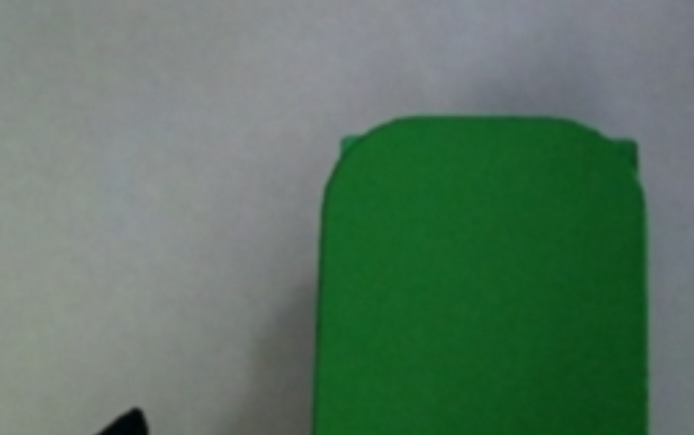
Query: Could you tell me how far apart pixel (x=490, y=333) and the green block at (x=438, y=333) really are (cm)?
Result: 0.4 centimeters
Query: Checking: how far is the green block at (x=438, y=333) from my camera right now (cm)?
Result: 9.2 centimeters
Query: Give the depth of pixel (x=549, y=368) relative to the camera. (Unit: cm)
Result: 9.0 centimeters
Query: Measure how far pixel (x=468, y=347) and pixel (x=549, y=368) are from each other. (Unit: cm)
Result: 0.7 centimeters
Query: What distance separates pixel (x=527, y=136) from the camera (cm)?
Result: 9.2 centimeters
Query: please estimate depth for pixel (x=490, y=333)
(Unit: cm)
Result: 9.1 centimeters
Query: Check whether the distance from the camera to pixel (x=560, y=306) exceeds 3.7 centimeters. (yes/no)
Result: yes
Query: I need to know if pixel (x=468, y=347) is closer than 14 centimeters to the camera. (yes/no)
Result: yes
